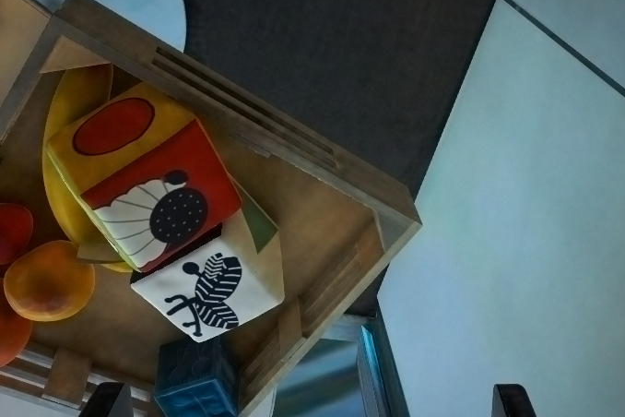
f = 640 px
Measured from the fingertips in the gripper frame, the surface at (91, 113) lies sixteen centimetres to the left, one centimetre up and twenty-six centimetres forward.
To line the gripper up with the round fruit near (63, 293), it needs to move nineteen centimetres to the left.
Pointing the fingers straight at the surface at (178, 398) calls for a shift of thirteen centimetres to the left and twenty-three centimetres down.
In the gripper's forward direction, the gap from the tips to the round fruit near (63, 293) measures twenty-six centimetres.
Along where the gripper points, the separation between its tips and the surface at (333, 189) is thirty-four centimetres.
